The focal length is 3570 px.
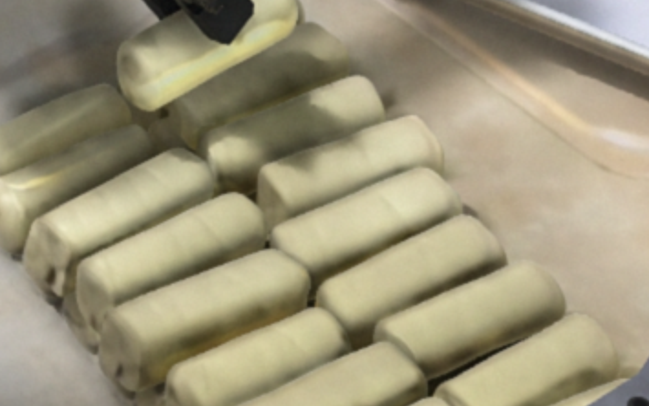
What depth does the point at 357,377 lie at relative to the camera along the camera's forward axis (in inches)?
44.72

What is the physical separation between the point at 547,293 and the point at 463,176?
11.5 centimetres

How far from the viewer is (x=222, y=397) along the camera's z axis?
3.704 ft

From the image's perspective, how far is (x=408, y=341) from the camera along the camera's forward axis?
3.755ft

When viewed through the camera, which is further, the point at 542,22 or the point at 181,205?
the point at 542,22

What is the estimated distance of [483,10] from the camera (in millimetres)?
1340

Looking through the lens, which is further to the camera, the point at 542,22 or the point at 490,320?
the point at 542,22

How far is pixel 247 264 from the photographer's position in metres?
1.168

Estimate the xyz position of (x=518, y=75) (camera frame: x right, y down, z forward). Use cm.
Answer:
(7.1, -4.7, 131.4)

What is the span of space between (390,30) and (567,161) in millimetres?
92

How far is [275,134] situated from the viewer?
1210mm

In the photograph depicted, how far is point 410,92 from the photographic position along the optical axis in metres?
1.304

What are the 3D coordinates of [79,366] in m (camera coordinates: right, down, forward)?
(-0.082, 0.055, 1.192)

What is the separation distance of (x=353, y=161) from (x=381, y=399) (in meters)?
0.105

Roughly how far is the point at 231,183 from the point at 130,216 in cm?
4.0

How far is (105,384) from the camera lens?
1187 millimetres

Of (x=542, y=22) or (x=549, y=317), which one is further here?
(x=542, y=22)
